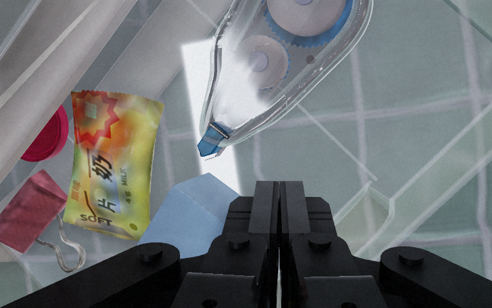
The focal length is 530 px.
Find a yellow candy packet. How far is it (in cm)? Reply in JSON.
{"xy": [117, 182], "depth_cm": 20.0}
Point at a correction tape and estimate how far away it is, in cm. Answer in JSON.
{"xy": [245, 81], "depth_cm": 18.2}
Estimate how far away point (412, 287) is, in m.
0.100
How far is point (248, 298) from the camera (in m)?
0.086
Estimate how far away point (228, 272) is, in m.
0.103
